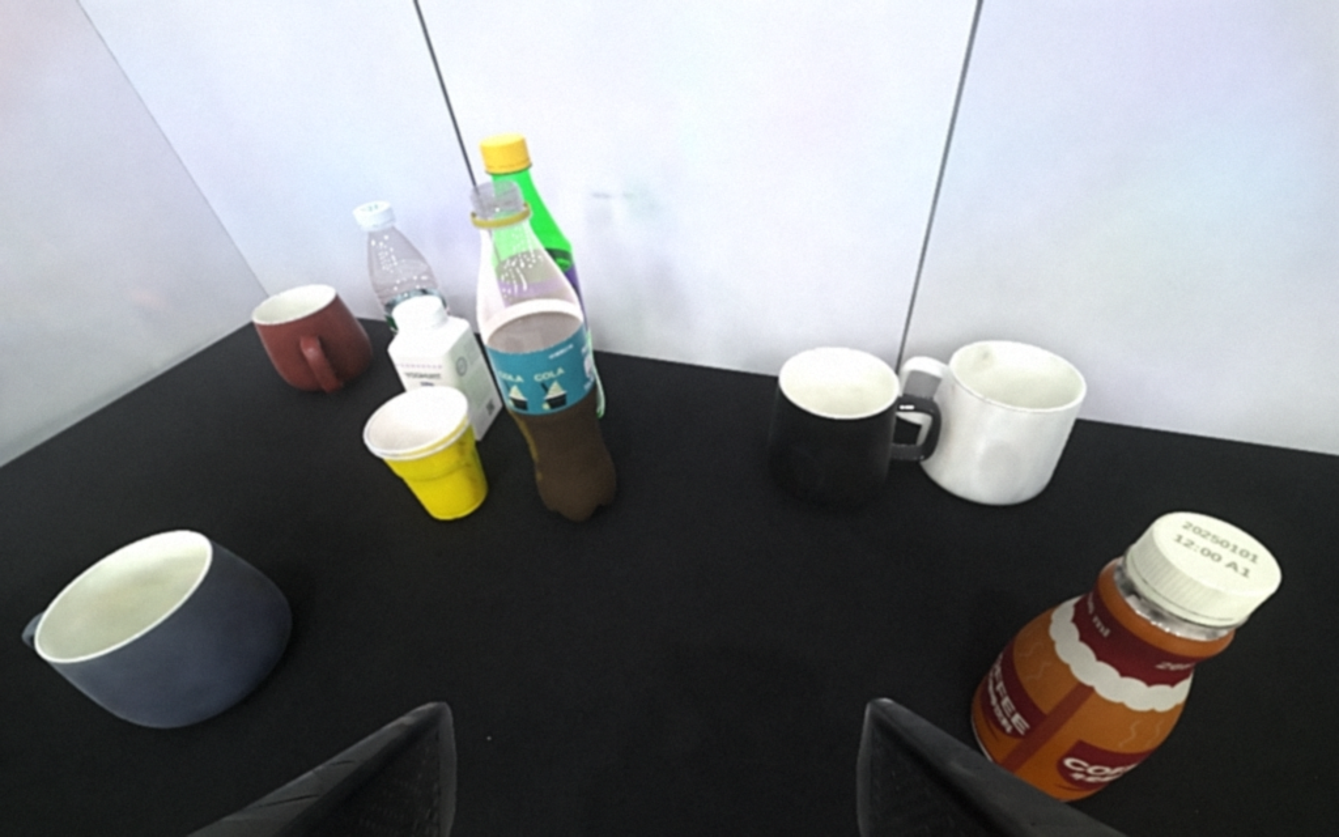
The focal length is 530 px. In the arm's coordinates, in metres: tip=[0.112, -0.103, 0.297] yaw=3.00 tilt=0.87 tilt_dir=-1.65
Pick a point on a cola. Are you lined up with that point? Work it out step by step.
Cola: at (559, 383)
Going straight down, the gripper lands: below the image
Error right in the image ~ -0.073 m
Error up in the image ~ 0.229 m
Image right, in the arm's axes = (cos(yaw), sin(yaw)) = (cos(3.00), sin(3.00)) = (-0.990, 0.141)
Image up, in the arm's axes = (-sin(yaw), cos(yaw)) = (-0.141, -0.990)
Move = error right * image right + error up * image up = -0.073 * (-0.990, 0.141) + 0.229 * (-0.141, -0.990) = (0.040, -0.237) m
Target = tip + move = (0.112, -0.103) + (0.040, -0.237) = (0.152, -0.340) m
Distance to move = sqrt(0.040**2 + (-0.237)**2) = 0.240 m
Lined up (within 0.02 m)? 0.240 >= 0.02, so no
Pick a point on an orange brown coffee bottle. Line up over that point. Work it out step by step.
Orange brown coffee bottle: at (1116, 695)
Going straight down, the gripper lands: below the image
Error right in the image ~ 0.161 m
Error up in the image ~ 0.053 m
Image right, in the arm's axes = (cos(yaw), sin(yaw)) = (cos(3.00), sin(3.00)) = (-0.990, 0.141)
Image up, in the arm's axes = (-sin(yaw), cos(yaw)) = (-0.141, -0.990)
Move = error right * image right + error up * image up = 0.161 * (-0.990, 0.141) + 0.053 * (-0.141, -0.990) = (-0.167, -0.030) m
Target = tip + move = (0.112, -0.103) + (-0.167, -0.030) = (-0.055, -0.133) m
Distance to move = sqrt((-0.167)**2 + (-0.030)**2) = 0.170 m
Lined up before moving (within 0.02 m)? 0.170 >= 0.02, so no
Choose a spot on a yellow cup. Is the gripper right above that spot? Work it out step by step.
Yellow cup: at (450, 471)
Going straight down, the gripper lands: below the image
Error right in the image ~ -0.174 m
Error up in the image ~ 0.243 m
Image right, in the arm's axes = (cos(yaw), sin(yaw)) = (cos(3.00), sin(3.00)) = (-0.990, 0.141)
Image up, in the arm's axes = (-sin(yaw), cos(yaw)) = (-0.141, -0.990)
Move = error right * image right + error up * image up = -0.174 * (-0.990, 0.141) + 0.243 * (-0.141, -0.990) = (0.138, -0.265) m
Target = tip + move = (0.112, -0.103) + (0.138, -0.265) = (0.250, -0.368) m
Distance to move = sqrt(0.138**2 + (-0.265)**2) = 0.299 m
Lined up (within 0.02 m)? 0.299 >= 0.02, so no
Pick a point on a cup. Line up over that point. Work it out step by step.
Cup: at (845, 404)
Going straight down, the gripper lands: below the image
Error right in the image ~ 0.132 m
Error up in the image ~ 0.311 m
Image right, in the arm's axes = (cos(yaw), sin(yaw)) = (cos(3.00), sin(3.00)) = (-0.990, 0.141)
Image up, in the arm's axes = (-sin(yaw), cos(yaw)) = (-0.141, -0.990)
Move = error right * image right + error up * image up = 0.132 * (-0.990, 0.141) + 0.311 * (-0.141, -0.990) = (-0.175, -0.289) m
Target = tip + move = (0.112, -0.103) + (-0.175, -0.289) = (-0.063, -0.392) m
Distance to move = sqrt((-0.175)**2 + (-0.289)**2) = 0.338 m
Lined up before moving (within 0.02 m)? 0.338 >= 0.02, so no
